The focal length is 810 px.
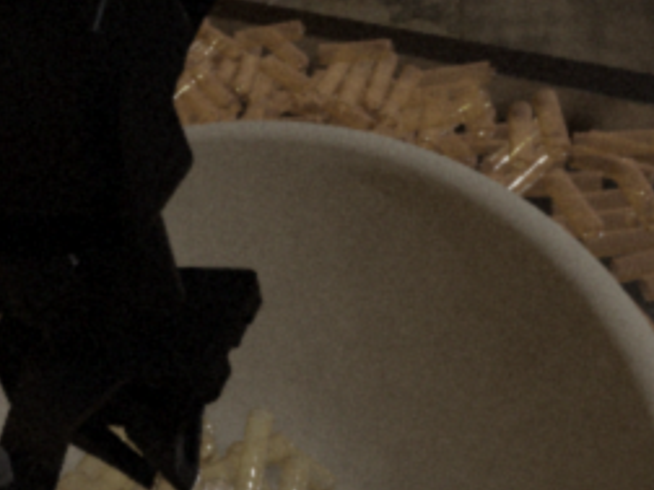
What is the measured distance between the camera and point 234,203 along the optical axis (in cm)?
45.0

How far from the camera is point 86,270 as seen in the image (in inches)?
10.25

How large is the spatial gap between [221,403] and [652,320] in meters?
0.24

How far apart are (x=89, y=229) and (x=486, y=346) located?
19.2cm

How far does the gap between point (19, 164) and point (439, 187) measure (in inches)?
8.38

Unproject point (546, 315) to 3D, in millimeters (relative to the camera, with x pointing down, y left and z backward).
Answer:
(30, -91, -354)

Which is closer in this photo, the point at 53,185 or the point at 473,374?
the point at 53,185

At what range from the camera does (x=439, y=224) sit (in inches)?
15.63

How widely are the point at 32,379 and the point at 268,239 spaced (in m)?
0.19

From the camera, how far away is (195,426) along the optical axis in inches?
13.81

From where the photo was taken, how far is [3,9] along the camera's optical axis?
25.5 centimetres

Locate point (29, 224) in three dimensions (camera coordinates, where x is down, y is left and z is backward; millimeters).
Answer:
(-8, 105, -276)

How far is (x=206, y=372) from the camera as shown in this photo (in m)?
0.27

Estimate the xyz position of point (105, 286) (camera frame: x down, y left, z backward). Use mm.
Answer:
(14, 76, -269)

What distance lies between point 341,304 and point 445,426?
0.279ft

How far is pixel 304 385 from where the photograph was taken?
0.44 m

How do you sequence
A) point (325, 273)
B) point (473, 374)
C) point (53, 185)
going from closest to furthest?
point (53, 185) < point (473, 374) < point (325, 273)

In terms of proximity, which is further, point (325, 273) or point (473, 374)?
point (325, 273)

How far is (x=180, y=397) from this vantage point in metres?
0.30

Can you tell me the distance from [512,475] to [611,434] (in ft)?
0.16

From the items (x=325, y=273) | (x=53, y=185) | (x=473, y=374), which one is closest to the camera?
(x=53, y=185)

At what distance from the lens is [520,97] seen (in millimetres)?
557
